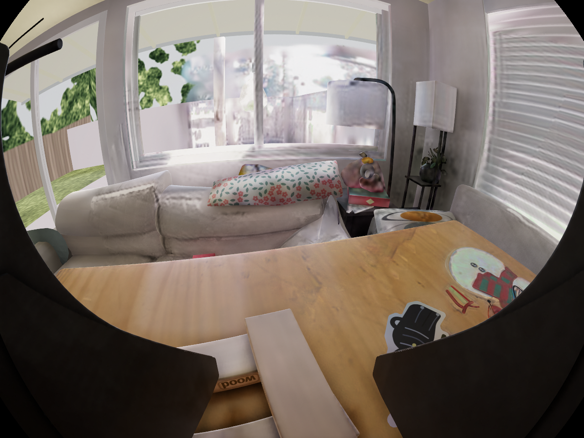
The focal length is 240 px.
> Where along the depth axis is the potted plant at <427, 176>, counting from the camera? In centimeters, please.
145.8 cm.
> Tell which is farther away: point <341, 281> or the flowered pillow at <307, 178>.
The flowered pillow at <307, 178>.
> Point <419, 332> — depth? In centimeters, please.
12.7 cm.
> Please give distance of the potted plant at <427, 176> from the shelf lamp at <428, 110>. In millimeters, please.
468 mm.
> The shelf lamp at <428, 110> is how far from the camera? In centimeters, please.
125.9 cm.
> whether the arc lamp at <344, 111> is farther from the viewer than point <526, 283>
Yes.
